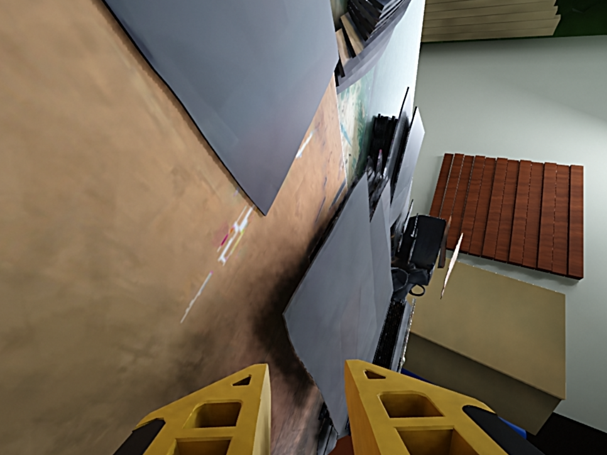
| distance from fingertips to the spot at pixel (125, 50) (cm) | 10.8 |
| the spot at pixel (335, 55) approach-axis distance ahead of gripper (cm) | 15.8 |
| planar TCP move to the spot at pixel (193, 234) (cm; positive means right and up) | [-4.5, 3.1] |
| the spot at pixel (193, 234) forward distance from tips along the approach axis (cm) | 4.0 |
| sideways move to the spot at pixel (335, 55) (cm; use signs: + is right) | 2.7 |
